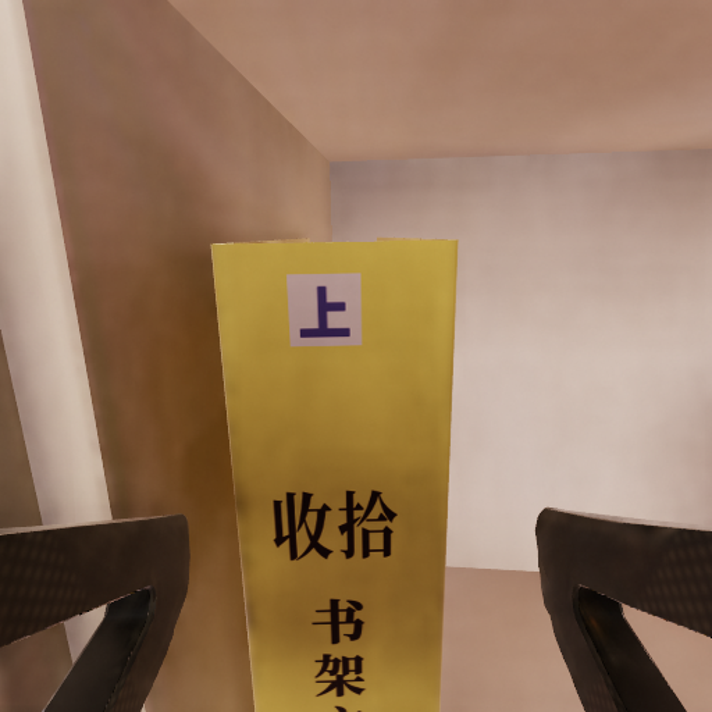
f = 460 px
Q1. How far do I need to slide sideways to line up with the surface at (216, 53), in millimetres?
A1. left: 39 mm

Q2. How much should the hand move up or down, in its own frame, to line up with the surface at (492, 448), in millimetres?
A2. down: 65 mm

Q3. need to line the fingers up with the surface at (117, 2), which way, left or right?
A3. left

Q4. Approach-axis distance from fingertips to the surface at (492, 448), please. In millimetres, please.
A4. 269 mm

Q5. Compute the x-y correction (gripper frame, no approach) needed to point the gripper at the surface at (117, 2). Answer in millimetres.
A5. left: 44 mm, then up: 96 mm

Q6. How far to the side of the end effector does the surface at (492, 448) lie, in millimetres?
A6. right: 105 mm

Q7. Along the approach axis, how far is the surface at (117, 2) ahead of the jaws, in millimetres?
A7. 8 mm

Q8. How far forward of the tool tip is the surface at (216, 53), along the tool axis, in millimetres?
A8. 53 mm

